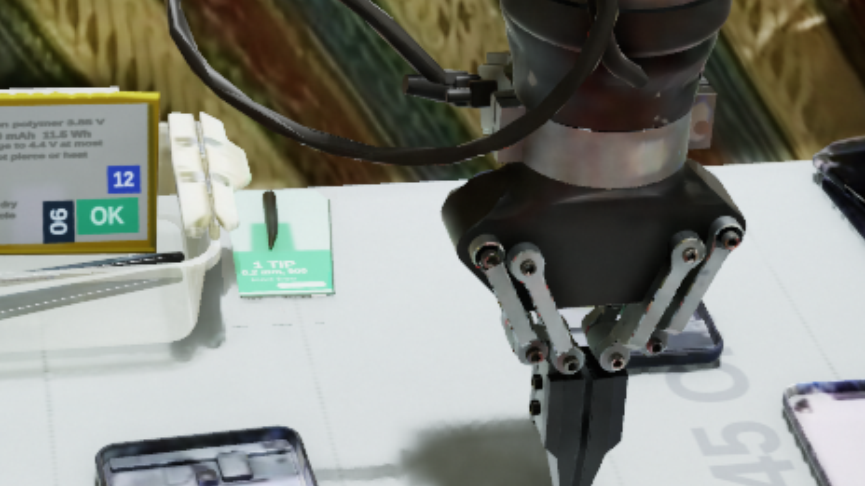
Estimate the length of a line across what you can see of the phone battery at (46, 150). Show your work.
True size ~ 6.6 cm
Edges: (46, 91), (48, 254)
Size in pixels = sqrt((48 - 46)**2 + (254 - 91)**2) = 163 px
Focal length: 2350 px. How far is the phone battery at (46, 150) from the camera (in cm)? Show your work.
Distance from the camera = focal length * true size / size in pixels = 2350 * 6.6 / 163 = 95.2 cm
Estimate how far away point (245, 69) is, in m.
0.963
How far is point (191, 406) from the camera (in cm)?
85.4
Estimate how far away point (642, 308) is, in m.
0.739
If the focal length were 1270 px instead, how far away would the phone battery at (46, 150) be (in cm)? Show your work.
Distance from the camera = focal length * true size / size in pixels = 1270 * 6.6 / 163 = 51.4 cm
